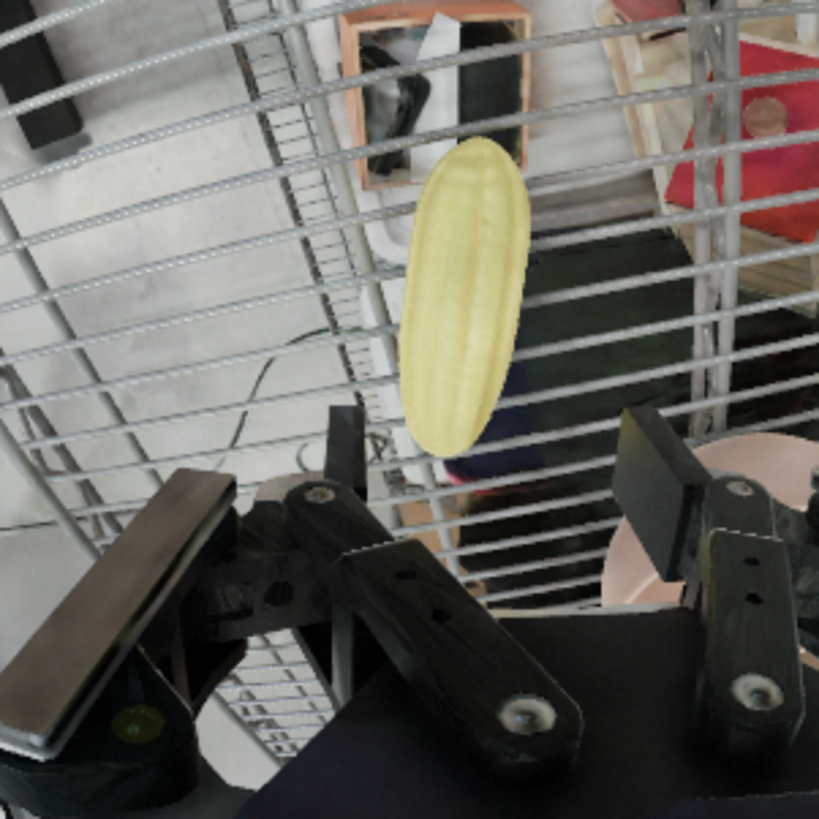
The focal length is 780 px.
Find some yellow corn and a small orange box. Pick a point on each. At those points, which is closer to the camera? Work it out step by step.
Yellow corn: at (453, 289), depth ≈ 19.6 cm
Small orange box: at (512, 9), depth ≈ 52.1 cm
Depths: 19.6 < 52.1
Closer: yellow corn
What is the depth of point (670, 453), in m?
0.141
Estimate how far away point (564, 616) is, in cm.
9.6
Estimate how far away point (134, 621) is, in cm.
8.4
